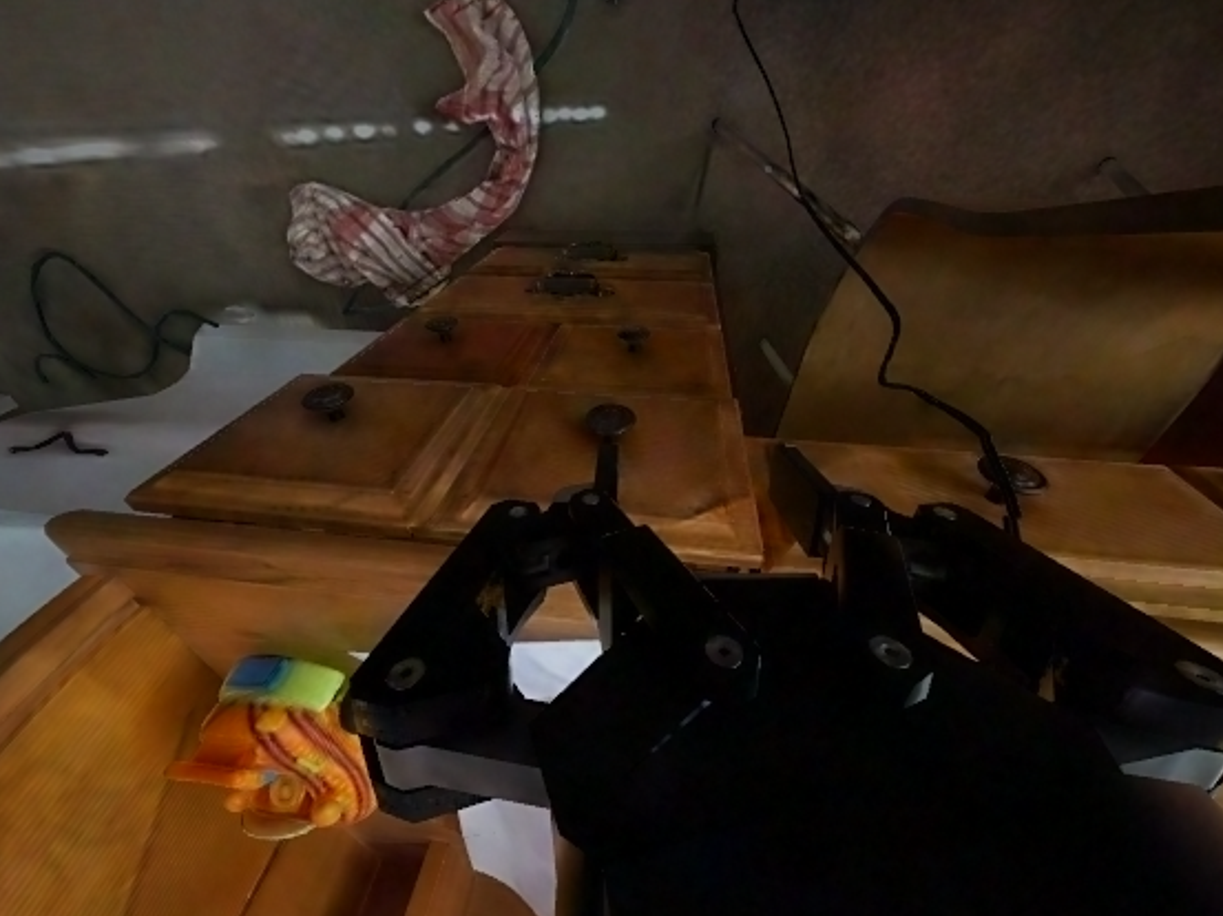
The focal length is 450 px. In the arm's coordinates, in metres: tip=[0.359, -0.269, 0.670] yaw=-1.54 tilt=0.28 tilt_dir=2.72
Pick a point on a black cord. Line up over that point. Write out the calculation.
Black cord: pixel (1011, 521)
Spot straight below the gripper: (687, 190)
Error right in the picture: about 0.145 m
Error up in the picture: about -0.039 m
Picture right, in the arm's axes = (cos(yaw), sin(yaw)) = (cos(-1.54), sin(-1.54)) = (0.031, -1.000)
Picture up, in the arm's axes = (-sin(yaw), cos(yaw)) = (1.000, 0.031)
Move = error right * picture right + error up * picture up = 0.145 * (0.031, -1.000) + (-0.039) * (1.000, 0.031) = (-0.035, -0.146) m
Goal = tip + move = (0.359, -0.269) + (-0.035, -0.146) = (0.324, -0.415) m
Distance to move = sqrt((-0.035)^2 + (-0.146)^2) = 0.150 m
Lined up before the move (within 0.02 m)? 0.150 >= 0.02, so no
